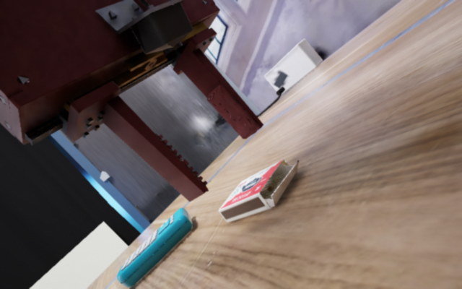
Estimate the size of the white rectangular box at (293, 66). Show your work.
Actual size ≈ 14.3 cm
Edges: (271, 85), (313, 49)
Size in the image = √((313 - 271)² + (85 - 49)²) = 55 px
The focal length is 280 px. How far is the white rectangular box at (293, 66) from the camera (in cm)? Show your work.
Depth = focal length × actual size / size in the image = 280 × 14.3 / 55 = 72.8 cm
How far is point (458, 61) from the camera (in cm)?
14.6
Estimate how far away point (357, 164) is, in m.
0.14
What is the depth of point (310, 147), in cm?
21.7
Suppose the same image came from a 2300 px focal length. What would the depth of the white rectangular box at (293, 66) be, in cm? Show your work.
Depth = focal length × actual size / size in the image = 2300 × 14.3 / 55 = 598.0 cm
